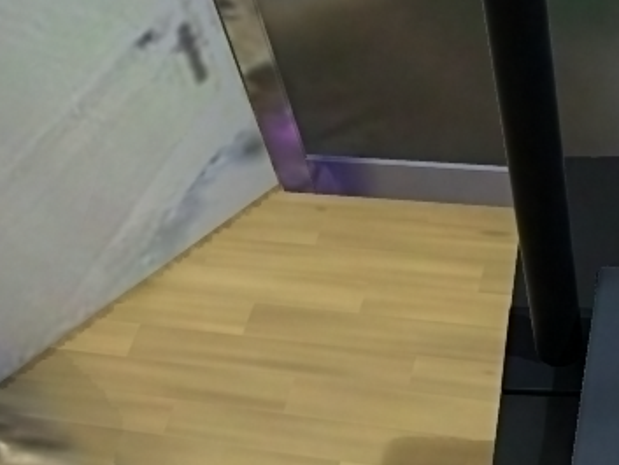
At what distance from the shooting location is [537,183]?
0.828 metres

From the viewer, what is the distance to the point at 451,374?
1980mm

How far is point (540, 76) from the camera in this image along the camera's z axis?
76.1 centimetres

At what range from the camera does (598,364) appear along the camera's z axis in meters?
0.856

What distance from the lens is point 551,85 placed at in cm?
77.3

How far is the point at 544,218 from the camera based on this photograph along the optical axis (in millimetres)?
854

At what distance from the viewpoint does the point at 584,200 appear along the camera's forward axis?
1090 mm

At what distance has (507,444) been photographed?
96.1cm
